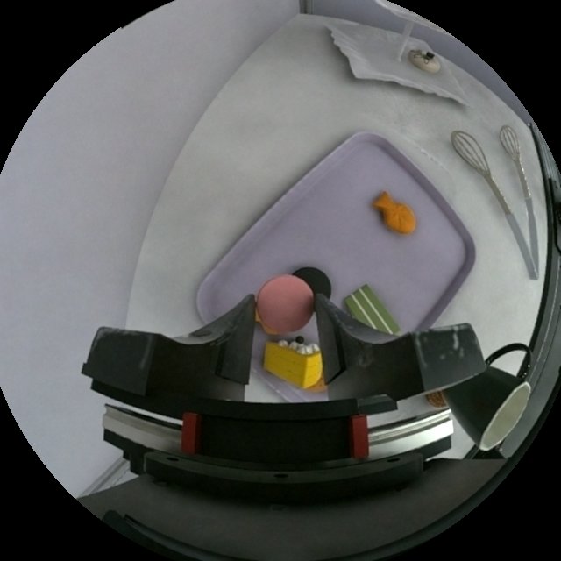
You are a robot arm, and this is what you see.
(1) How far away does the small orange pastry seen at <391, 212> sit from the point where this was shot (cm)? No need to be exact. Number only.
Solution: 19
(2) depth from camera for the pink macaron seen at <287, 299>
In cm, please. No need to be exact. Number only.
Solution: 15
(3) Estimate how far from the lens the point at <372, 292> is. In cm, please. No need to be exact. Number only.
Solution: 20
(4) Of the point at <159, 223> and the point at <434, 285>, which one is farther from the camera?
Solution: point at <159, 223>
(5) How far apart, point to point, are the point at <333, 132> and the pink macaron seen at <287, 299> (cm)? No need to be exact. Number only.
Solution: 22
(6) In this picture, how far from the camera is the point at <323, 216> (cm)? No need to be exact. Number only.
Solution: 21
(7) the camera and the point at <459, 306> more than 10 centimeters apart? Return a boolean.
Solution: True
